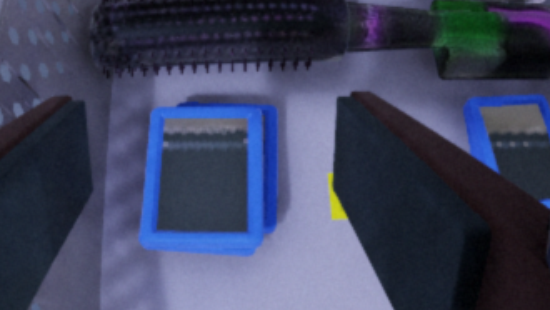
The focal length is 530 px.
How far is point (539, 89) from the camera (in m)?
0.224
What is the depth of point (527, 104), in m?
0.205
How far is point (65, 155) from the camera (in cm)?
8.8
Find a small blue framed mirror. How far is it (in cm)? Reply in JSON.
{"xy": [184, 170], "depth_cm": 18.7}
